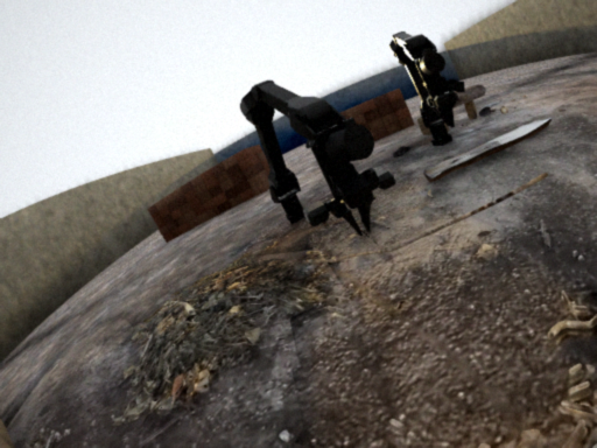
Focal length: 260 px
Q1. Is pixel (459,356) farther from the camera than pixel (381,349), or is it the other way around? Answer in a sentence.
A1. Between pixel (459,356) and pixel (381,349), the one lying at greater depth is pixel (381,349).

Q2. Is the distance from the camera to pixel (444,396) smaller than the distance from the camera to pixel (423,131)? Answer yes or no.
A2. Yes.

Q3. What's the 3D distance pixel (381,349) to pixel (423,131)? Answer in a sentence.
A3. The distance of pixel (381,349) from pixel (423,131) is about 1.183 metres.

Q4. Is pixel (455,316) nearer to the point the photo was taken from than pixel (168,341)? Answer yes or no.
A4. Yes.

Q5. How far away from the viewer does pixel (427,327) sit? Answer in a sentence.
A5. The distance from the camera to pixel (427,327) comes out to 0.248 metres.

Q6. Compute the norm of the vector from pixel (459,356) to pixel (444,396). Answer in a sentence.
A6. In the real scene, pixel (459,356) and pixel (444,396) are separated by 0.044 metres, point to point.

